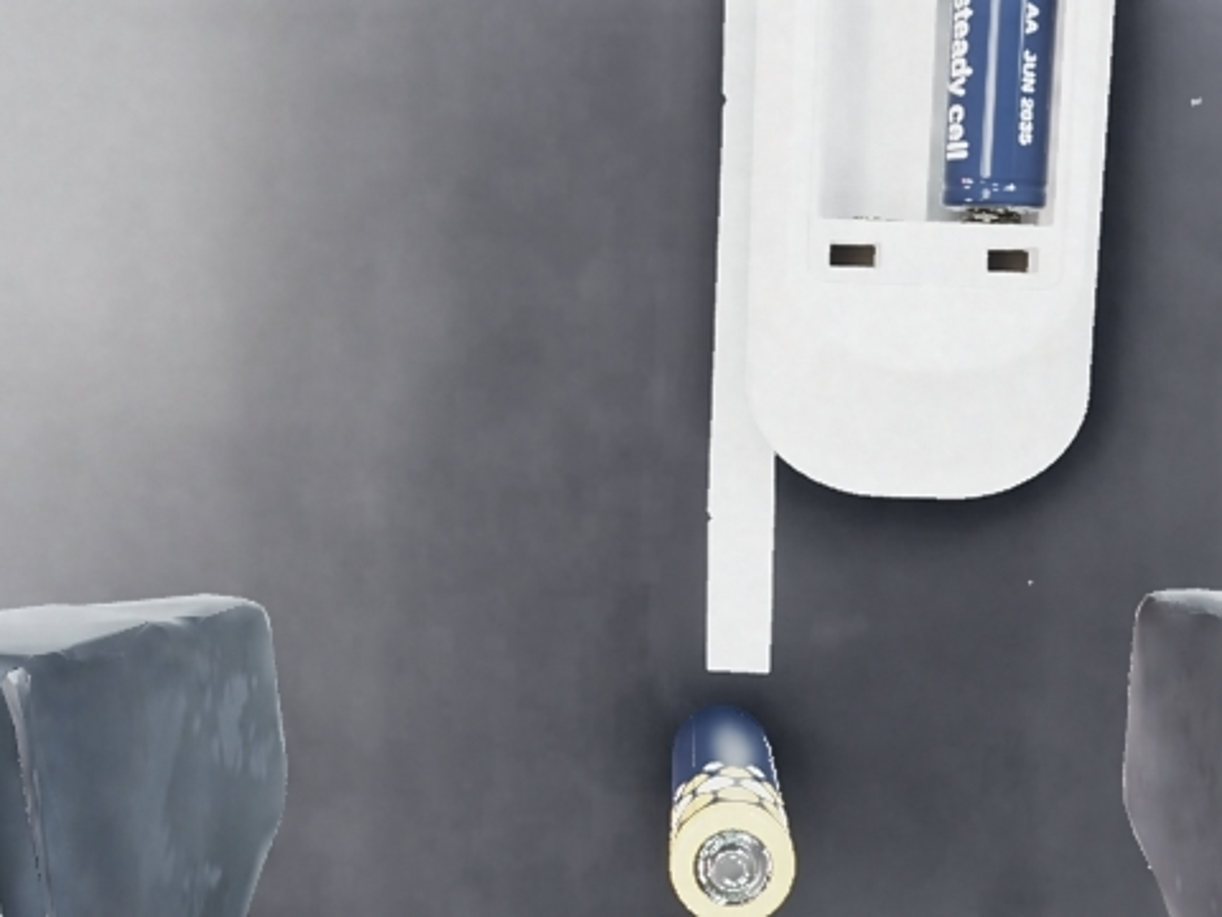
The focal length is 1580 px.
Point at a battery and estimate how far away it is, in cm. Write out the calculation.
Location: (739, 790)
Opposite edges: (672, 811), (783, 811)
Apparent span = 783 - 672 = 111 px
True span: about 1.4 cm
Depth = focal length * true span / apparent span = 1580 * 1.4 / 111 = 19.9 cm
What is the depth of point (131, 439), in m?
0.228
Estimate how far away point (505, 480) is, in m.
0.228
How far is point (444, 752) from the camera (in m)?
0.232
